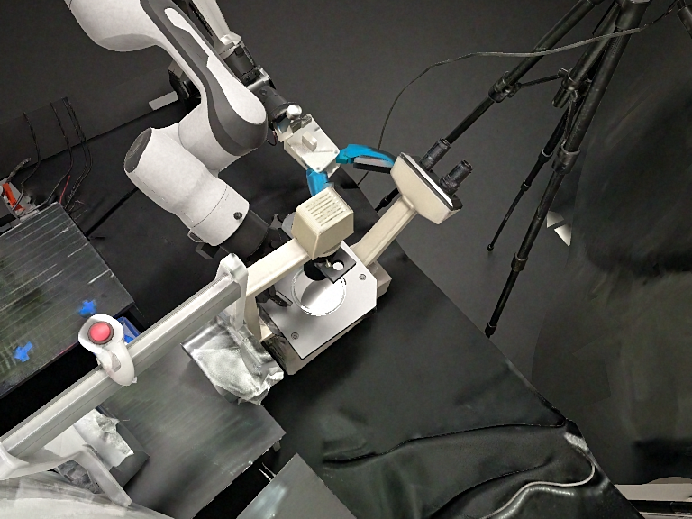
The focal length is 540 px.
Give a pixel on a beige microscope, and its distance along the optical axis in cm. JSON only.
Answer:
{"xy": [424, 190], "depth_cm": 89.0}

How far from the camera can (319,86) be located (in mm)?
2261

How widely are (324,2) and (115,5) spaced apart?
1892mm

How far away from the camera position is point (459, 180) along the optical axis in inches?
34.29

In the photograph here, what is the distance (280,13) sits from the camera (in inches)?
94.51

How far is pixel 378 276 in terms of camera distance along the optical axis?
1.051 metres

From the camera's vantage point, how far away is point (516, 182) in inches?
85.43

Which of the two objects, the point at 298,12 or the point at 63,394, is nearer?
the point at 63,394

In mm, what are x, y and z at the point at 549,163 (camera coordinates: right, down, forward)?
(836, -395, 2222)

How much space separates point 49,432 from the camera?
0.501 meters

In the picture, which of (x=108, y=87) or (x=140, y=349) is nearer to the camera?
(x=140, y=349)

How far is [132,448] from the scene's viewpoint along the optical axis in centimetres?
74.7

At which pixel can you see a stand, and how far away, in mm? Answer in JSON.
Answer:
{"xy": [75, 452], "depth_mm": 655}

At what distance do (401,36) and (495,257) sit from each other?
1.107 meters

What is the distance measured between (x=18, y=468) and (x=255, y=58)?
2.087 metres

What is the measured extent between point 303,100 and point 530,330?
126.8cm

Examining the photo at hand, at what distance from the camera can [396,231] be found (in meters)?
0.937

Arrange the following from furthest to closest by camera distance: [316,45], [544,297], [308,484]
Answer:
[316,45], [544,297], [308,484]

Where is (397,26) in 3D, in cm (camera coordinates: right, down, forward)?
(23.4, -105.1, 243.7)
